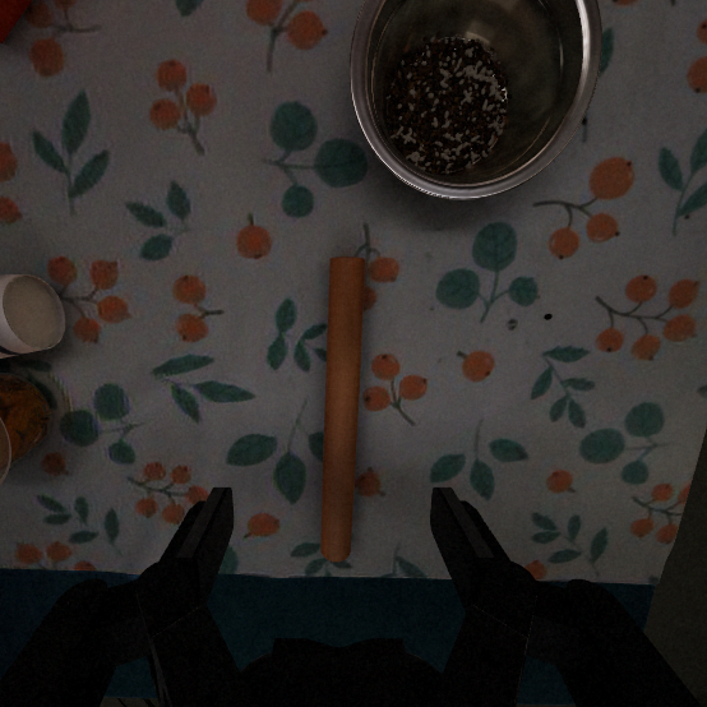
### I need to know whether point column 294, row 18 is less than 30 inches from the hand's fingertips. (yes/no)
yes

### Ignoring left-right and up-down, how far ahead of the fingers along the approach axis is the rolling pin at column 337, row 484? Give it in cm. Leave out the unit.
9.2

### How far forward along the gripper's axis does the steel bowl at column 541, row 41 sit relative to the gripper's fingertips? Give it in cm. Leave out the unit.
9.3

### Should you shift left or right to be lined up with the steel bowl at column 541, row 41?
right

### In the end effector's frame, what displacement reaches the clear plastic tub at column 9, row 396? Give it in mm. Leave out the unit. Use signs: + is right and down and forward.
[-229, -13, 91]

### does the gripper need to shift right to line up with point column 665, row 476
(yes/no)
yes

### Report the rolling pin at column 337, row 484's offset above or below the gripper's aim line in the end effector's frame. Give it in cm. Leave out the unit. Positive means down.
5.9

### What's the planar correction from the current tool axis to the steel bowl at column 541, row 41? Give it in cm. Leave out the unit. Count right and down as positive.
[12.3, -23.0]

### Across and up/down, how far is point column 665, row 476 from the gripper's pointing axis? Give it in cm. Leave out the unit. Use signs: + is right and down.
[28.6, 6.8]

